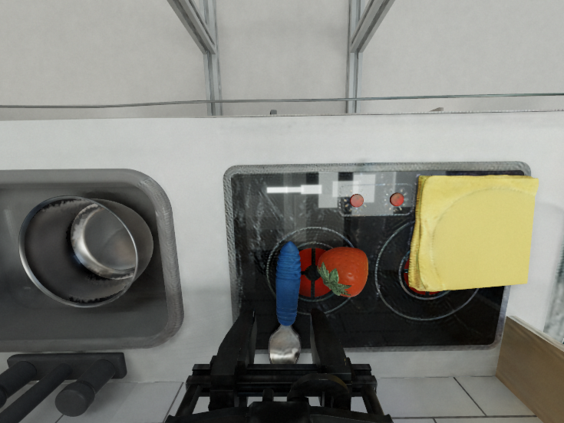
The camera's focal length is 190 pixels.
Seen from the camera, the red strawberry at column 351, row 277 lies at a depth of 0.144 m.
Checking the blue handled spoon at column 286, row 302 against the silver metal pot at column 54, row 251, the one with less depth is the blue handled spoon.
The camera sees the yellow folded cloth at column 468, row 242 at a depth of 0.173 m.
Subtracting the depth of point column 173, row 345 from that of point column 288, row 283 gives -0.036 m.
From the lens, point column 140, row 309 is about 0.240 m away.
